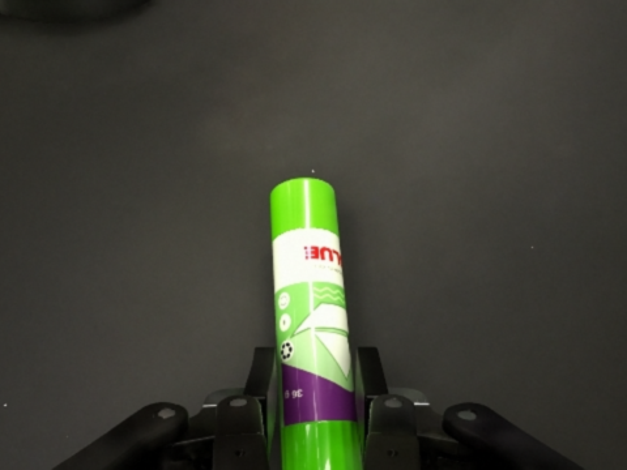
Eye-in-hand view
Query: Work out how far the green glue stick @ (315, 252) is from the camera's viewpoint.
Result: 207 millimeters
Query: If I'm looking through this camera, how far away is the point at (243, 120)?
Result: 281 millimeters
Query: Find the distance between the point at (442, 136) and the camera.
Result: 277 millimeters
